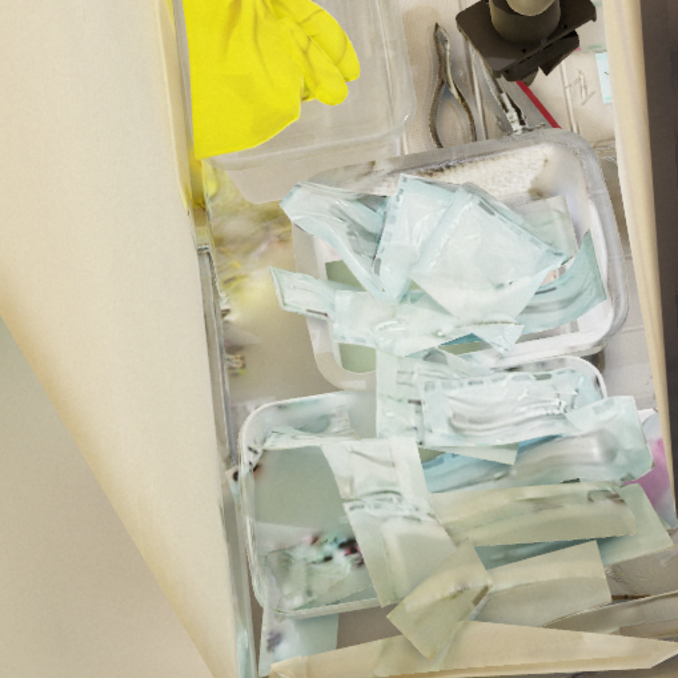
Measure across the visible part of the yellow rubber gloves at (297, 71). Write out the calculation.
Actual span ≈ 13.6 cm
Edge pixels: (190, 80), (359, 66)
Span in the image = sqrt((359 - 190)^2 + (80 - 66)^2) = 170 px
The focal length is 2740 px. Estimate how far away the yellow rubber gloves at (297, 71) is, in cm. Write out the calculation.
Depth = focal length * actual span / span in the image = 2740 * 13.6 / 170 = 219.2 cm
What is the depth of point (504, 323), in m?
2.220
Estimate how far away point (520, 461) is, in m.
2.162
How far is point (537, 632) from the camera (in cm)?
204.9
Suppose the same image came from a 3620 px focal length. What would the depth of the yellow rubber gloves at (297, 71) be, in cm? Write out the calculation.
Depth = focal length * actual span / span in the image = 3620 * 13.6 / 170 = 289.6 cm
